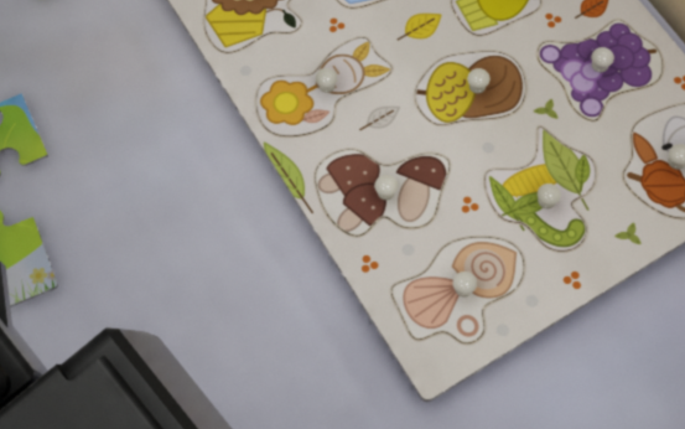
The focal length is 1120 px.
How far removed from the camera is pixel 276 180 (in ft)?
1.915

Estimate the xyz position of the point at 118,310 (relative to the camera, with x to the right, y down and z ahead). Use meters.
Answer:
(-0.112, 0.048, 0.558)

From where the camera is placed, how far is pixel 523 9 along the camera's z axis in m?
0.613

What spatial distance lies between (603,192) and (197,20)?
0.777 feet

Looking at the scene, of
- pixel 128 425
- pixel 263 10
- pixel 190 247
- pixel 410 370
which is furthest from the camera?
pixel 263 10

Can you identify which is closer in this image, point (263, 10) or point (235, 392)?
point (235, 392)

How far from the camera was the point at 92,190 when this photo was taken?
0.584m

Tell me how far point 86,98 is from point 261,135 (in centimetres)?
10.1

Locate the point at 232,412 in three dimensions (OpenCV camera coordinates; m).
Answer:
(-0.053, 0.094, 0.536)

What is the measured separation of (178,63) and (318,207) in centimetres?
11.9

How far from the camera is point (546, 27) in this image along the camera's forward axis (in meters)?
0.608

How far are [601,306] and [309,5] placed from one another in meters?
0.226

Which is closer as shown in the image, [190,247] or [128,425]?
[128,425]

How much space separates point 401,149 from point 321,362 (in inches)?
4.68

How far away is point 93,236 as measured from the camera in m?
0.574

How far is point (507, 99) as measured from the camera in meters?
0.591

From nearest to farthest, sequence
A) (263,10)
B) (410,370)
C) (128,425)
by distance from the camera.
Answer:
1. (128,425)
2. (410,370)
3. (263,10)

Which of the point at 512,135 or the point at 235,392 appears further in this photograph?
the point at 512,135

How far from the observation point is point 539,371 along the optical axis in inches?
21.25

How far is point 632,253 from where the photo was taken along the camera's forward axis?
1.821 ft

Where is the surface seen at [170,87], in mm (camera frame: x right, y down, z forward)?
(-93, -69, 608)

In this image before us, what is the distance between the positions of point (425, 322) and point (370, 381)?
38 mm

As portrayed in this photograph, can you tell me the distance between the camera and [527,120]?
1.922 feet
